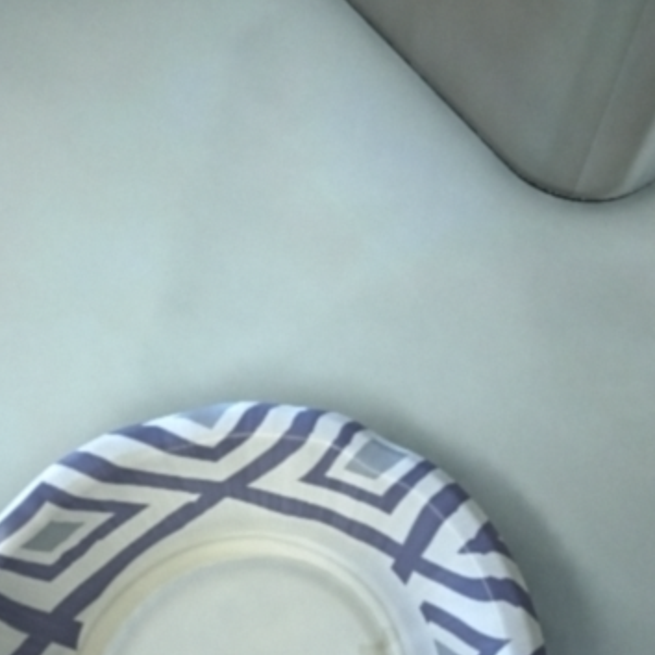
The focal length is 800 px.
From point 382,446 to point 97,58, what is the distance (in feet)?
0.686

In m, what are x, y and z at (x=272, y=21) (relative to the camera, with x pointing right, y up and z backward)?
(-0.022, 0.127, -0.336)

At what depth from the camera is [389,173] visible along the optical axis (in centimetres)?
29.8

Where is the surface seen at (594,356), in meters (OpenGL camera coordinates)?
(0.089, -0.010, -0.260)

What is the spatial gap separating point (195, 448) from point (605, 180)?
168 mm

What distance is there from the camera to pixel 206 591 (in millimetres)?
228

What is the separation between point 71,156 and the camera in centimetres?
30.6

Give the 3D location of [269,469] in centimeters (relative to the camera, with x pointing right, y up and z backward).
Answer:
(-1.5, -3.9, -22.0)

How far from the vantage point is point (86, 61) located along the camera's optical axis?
0.328m

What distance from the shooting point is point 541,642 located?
189mm

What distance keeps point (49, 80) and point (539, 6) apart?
0.633ft

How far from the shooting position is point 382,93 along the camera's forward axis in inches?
12.44

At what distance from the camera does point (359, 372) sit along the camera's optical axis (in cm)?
26.0

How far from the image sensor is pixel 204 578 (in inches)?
9.06

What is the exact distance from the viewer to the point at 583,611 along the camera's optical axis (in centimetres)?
22.3

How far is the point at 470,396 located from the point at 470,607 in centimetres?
7.6
